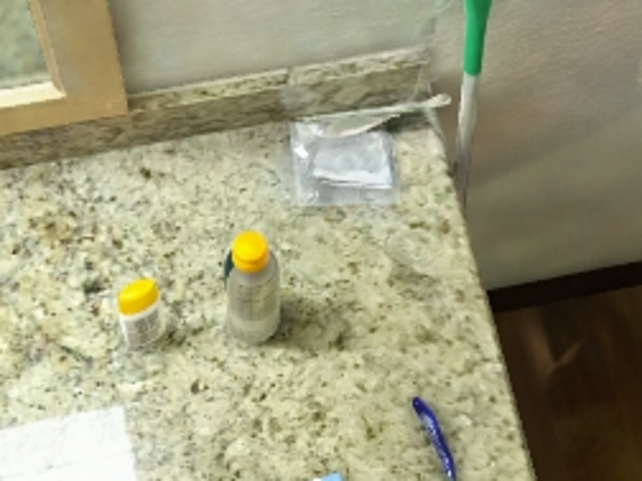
Query: Give me the range from the camera to the surface at (503,156). No need to be exact.
Result: 6 feet
Query: Looking at this photo, is the clear plastic packet at (375,181) farther from the camera than the surface at (610,413)?
Result: no
Query: What's the range from the camera to the surface at (564,321)? No need to be exact.
Result: 8 feet
Query: Looking at this photo, what's the depth of the blue razor at (439,444)? No need to be exact.
Result: 5 feet
